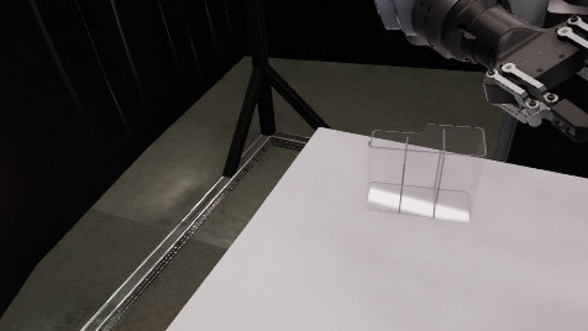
Say how far the spot at pixel (250, 140) is from the spot at pixel (168, 247).
A) 1.56 m
B) 0.72 m
Answer: B
Relative to the camera, is the spot at pixel (168, 247) nearer than the spot at pixel (504, 105)?
A) No
B) Yes
Answer: A
How far from the camera would you say the spot at pixel (248, 140) is?
A) 2.04 m
B) 1.34 m
Answer: A
distance camera the spot at pixel (31, 174)
A) 2.90 m
B) 0.74 m
C) 5.75 m
D) 1.46 m
Answer: D
